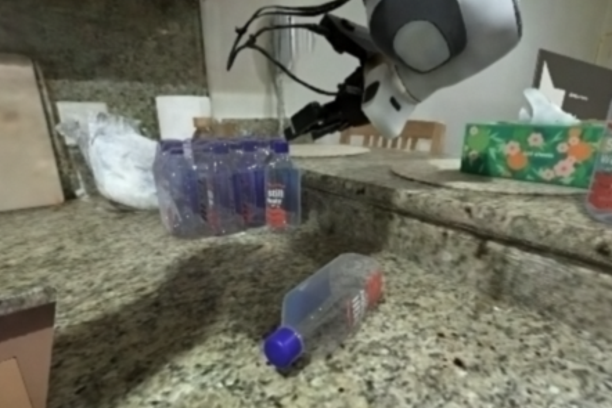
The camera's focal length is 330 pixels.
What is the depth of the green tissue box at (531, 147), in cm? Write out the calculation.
Real size ~ 9.0 cm
Opposite edges: (527, 180), (535, 124)
Size in the image = sqrt((535 - 527)**2 + (180 - 124)**2) = 57 px
Distance = focal length * real size / size in the image = 330 * 9.0 / 57 = 52.1 cm
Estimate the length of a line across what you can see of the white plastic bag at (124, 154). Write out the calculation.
Real size ~ 16.5 cm
Opposite edges: (94, 175), (148, 138)
Size in the image = sqrt((148 - 94)**2 + (175 - 138)**2) = 65 px
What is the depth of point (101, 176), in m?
0.759
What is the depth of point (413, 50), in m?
0.343
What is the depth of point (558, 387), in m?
0.286
